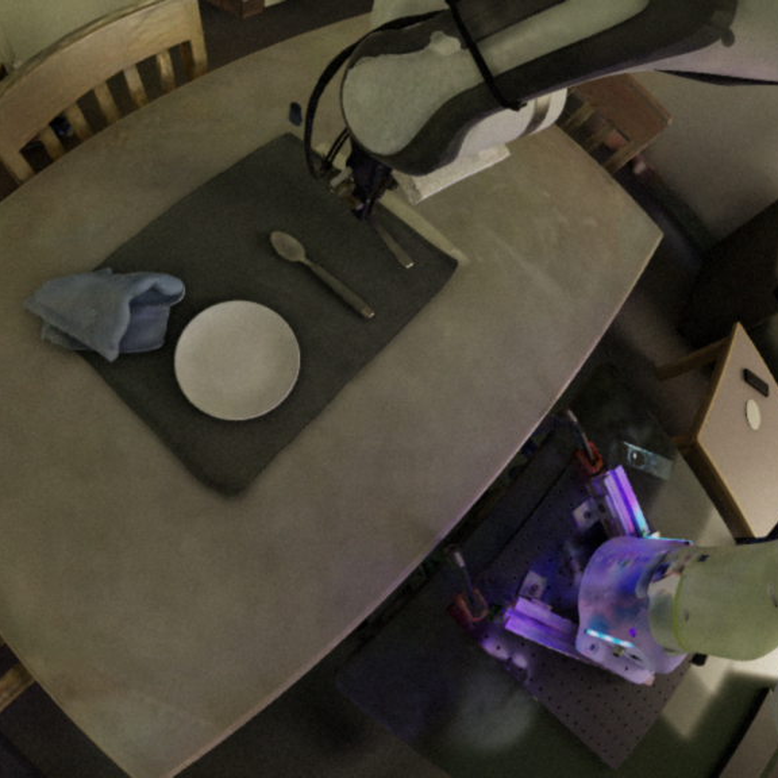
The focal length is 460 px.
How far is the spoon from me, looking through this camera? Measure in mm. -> 562 mm
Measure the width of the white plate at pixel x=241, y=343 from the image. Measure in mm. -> 141 mm
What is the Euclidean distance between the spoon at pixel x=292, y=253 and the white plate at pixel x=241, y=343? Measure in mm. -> 138 mm
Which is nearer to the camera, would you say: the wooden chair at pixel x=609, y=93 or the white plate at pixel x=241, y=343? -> the white plate
